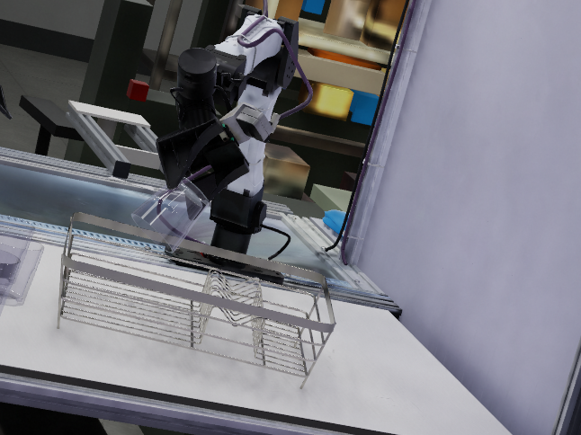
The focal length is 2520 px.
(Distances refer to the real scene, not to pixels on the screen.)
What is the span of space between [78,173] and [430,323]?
0.838 metres

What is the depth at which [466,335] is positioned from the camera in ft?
13.242

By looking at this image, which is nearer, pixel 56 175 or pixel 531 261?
pixel 531 261

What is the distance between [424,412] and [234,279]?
0.602 meters

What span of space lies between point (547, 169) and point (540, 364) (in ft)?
1.025

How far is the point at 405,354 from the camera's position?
401.2 centimetres

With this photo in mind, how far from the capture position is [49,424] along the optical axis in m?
4.300

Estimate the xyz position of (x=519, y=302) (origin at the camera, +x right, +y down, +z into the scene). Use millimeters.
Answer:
(351, 130, 3871)

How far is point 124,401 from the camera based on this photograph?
340.1 centimetres

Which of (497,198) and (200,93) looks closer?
(200,93)

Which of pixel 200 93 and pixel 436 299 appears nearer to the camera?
pixel 200 93

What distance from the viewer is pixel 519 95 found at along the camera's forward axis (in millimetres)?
4019

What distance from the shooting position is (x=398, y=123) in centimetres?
449.0

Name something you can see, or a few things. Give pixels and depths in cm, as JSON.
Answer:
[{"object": "wire dish rack", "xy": [223, 302], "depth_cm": 357.7}, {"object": "clear cup", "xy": [164, 221], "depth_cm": 363.5}]

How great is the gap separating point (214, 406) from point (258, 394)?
113 mm

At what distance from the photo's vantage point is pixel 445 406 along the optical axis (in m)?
3.772

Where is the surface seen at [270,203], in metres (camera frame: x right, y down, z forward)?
(-0.039, -0.027, 4.881)

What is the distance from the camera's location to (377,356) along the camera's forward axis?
3954 mm
